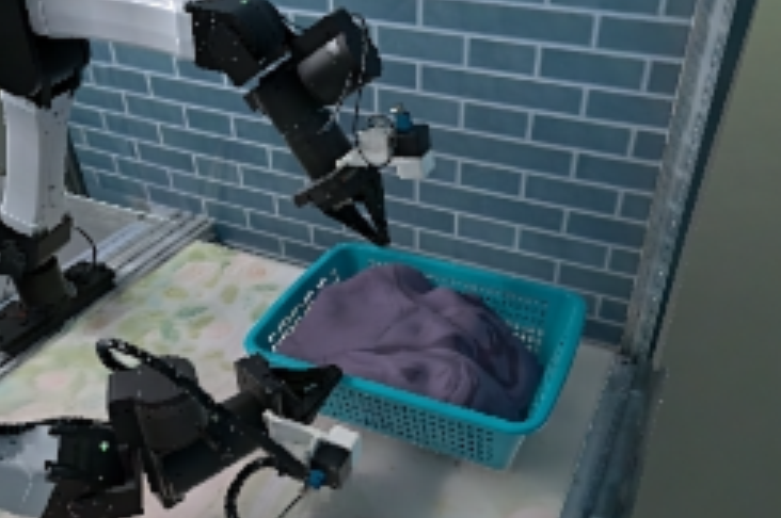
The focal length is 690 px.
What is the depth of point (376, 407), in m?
0.76
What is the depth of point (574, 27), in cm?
78.7
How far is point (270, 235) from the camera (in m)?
1.17
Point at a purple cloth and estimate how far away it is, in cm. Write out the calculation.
Position in the image: (408, 340)
Opposite edges: (314, 301), (540, 367)
Size in pixels = sqrt((540 - 314)**2 + (367 - 301)**2) = 235 px
Actual size ~ 28.5 cm
Distance from the camera = focal length * actual size / size in pixels = 690 * 28.5 / 235 = 83.7 cm
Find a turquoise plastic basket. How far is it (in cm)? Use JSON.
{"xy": [568, 305], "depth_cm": 85.9}
